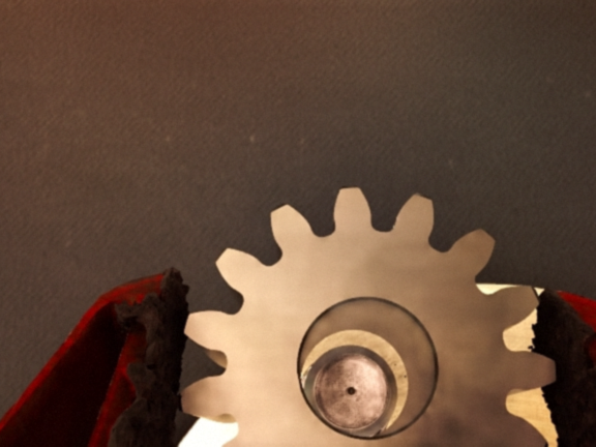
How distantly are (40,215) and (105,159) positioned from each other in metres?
0.017

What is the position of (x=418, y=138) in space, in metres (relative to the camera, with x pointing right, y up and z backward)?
(0.025, 0.018, -0.170)

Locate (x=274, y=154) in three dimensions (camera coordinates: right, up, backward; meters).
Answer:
(-0.005, 0.014, -0.169)

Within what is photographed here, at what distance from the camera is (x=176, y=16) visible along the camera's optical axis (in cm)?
17.8

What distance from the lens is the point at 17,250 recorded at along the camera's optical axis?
0.165 meters

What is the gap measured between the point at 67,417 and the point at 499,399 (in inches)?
1.79

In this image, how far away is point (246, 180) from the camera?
168mm

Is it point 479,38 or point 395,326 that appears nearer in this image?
point 395,326

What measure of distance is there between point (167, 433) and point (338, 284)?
0.99 inches

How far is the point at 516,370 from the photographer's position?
90 mm

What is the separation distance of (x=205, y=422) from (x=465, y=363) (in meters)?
0.070

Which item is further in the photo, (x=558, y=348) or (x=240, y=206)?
(x=240, y=206)

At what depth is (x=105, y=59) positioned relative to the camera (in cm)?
17.6

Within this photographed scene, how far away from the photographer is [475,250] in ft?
0.306

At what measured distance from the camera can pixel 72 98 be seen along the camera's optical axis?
0.173 m

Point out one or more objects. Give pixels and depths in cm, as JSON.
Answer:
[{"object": "gear", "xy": [460, 391], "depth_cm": 8.9}]

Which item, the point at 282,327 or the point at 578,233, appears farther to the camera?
the point at 578,233

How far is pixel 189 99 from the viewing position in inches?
6.81
